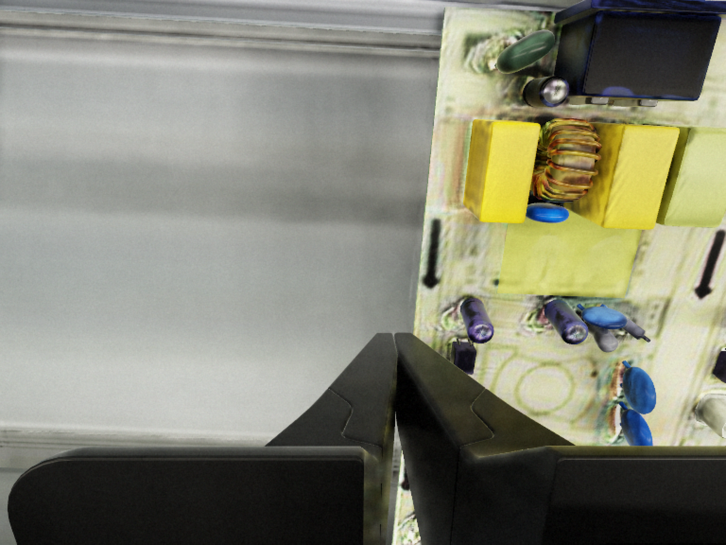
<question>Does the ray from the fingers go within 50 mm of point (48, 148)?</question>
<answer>no</answer>
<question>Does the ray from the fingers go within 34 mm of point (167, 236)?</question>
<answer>no</answer>
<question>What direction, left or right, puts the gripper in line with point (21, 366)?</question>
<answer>Hmm, left.</answer>
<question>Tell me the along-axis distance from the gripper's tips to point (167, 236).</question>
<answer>Something like 5.4 cm.</answer>
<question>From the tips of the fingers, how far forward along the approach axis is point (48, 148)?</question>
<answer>About 5.4 cm.</answer>
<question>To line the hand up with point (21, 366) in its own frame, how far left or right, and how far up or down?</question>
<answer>Go 13.7 cm to the left and 3.7 cm down.</answer>
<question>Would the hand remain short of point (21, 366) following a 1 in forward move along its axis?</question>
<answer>yes</answer>
